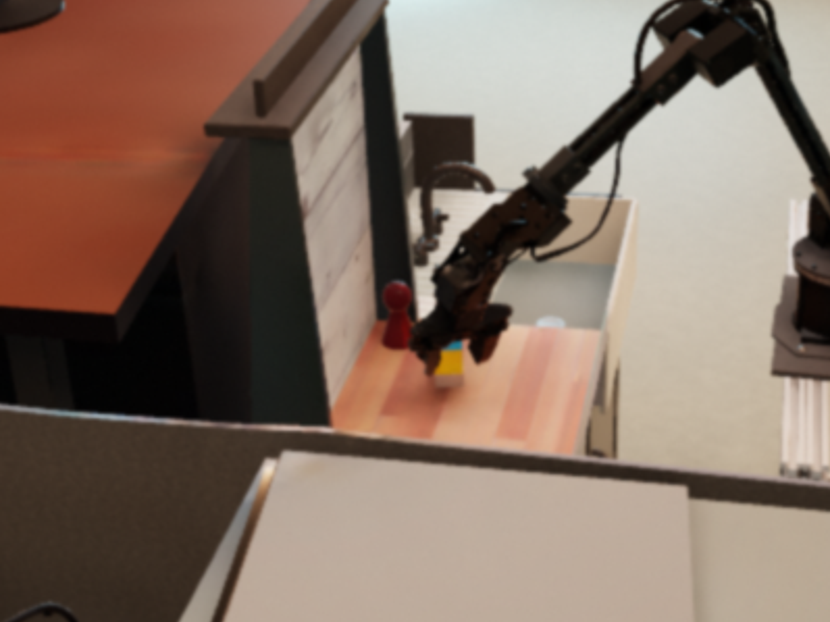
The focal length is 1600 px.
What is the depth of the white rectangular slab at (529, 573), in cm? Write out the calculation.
True span ≈ 30.7 cm
Edges: (235, 552), (692, 586)
Apparent span = √((692 − 235)² + (586 − 552)²) = 458 px
Distance = focal length × true span / apparent span = 1600 × 30.7 / 458 = 107.2 cm
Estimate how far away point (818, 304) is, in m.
1.497
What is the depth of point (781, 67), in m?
1.374
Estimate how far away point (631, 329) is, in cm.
278.1
